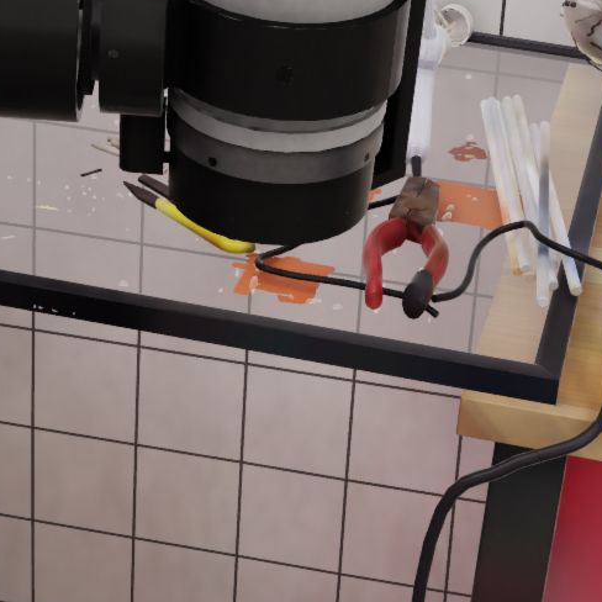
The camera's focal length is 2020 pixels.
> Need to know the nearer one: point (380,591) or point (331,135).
point (331,135)
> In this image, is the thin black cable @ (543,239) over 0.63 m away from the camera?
Yes.
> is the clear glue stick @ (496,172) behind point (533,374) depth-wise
Yes.
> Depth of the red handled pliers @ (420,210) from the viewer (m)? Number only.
1.28
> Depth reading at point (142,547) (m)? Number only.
1.95
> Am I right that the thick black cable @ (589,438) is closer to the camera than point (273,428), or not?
Yes.
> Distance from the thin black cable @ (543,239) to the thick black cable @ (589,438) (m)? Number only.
0.19
